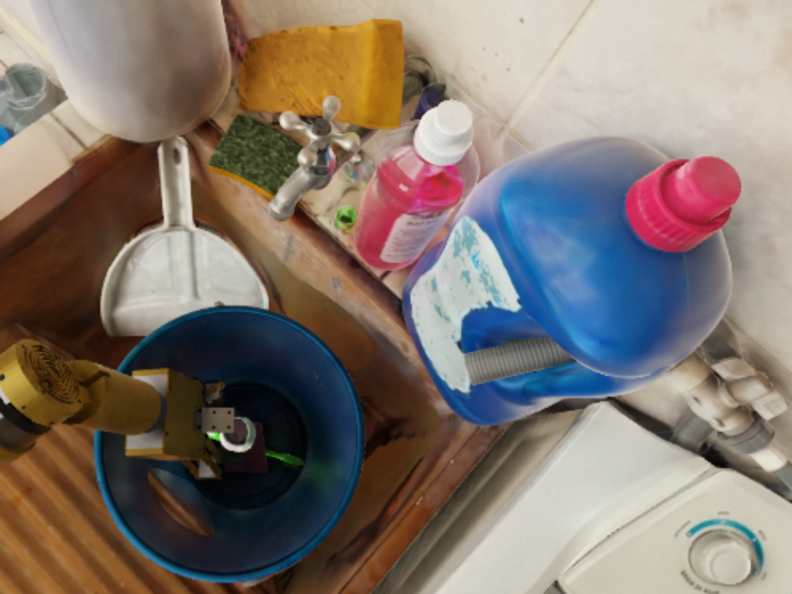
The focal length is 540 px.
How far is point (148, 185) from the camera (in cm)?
70.7
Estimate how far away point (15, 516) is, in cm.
57.0
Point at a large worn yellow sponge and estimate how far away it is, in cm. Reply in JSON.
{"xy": [309, 70], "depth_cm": 50.8}
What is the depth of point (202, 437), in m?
0.594
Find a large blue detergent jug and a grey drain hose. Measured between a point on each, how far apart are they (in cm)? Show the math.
Large blue detergent jug: pixel (504, 263), depth ≈ 37.5 cm
Grey drain hose: pixel (522, 355), depth ≈ 42.5 cm
Offset across the image ≈ 7.4 cm
Depth offset = 42.5 - 37.5 = 5.0 cm
Straight-line distance = sqrt(offset across the image^2 + depth offset^2) = sqrt(7.4^2 + 5.0^2) = 8.9 cm
